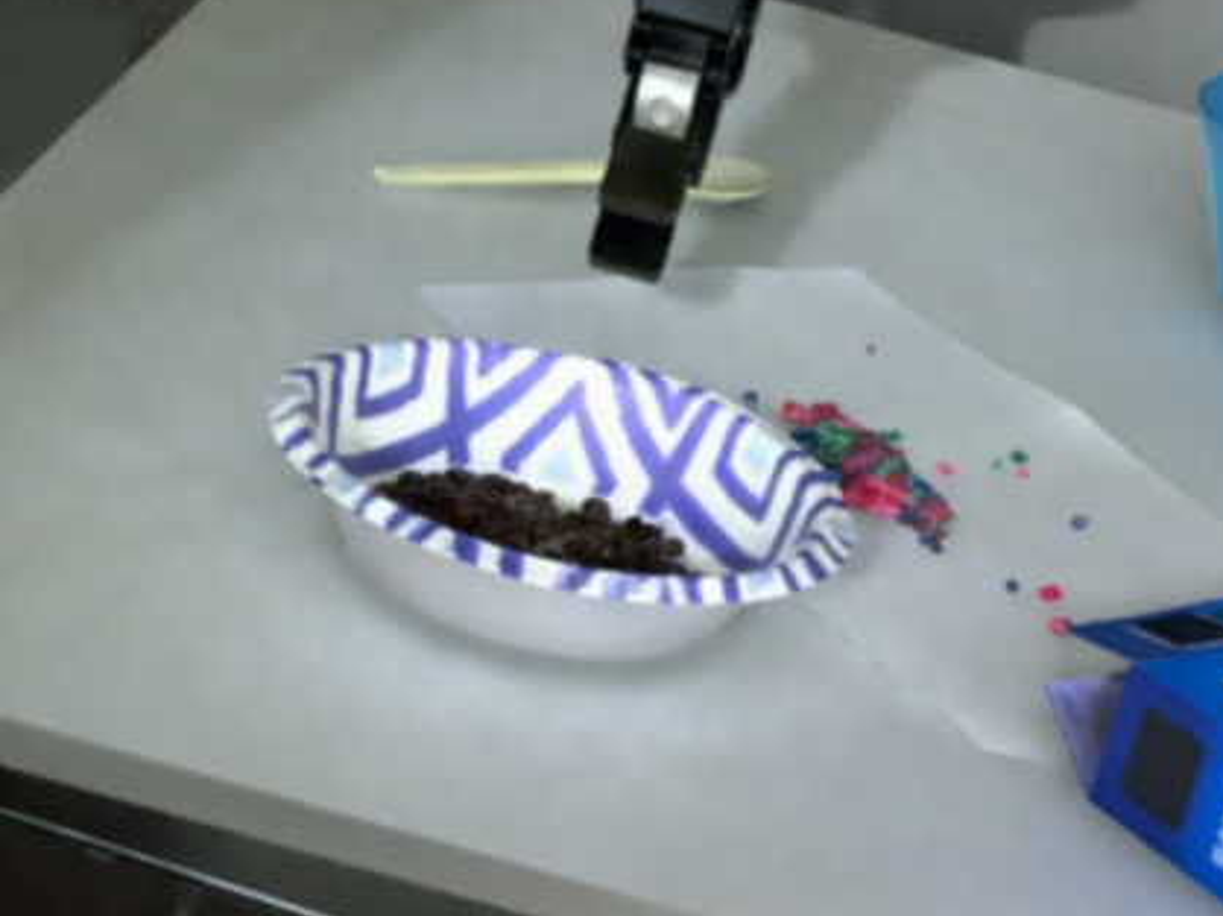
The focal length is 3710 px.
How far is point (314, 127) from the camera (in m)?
1.246
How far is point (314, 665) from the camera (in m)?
0.883
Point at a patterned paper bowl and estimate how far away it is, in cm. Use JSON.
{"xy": [621, 446], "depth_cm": 100.7}
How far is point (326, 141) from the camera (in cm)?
123.5
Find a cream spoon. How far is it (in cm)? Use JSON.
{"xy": [472, 177], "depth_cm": 122.5}
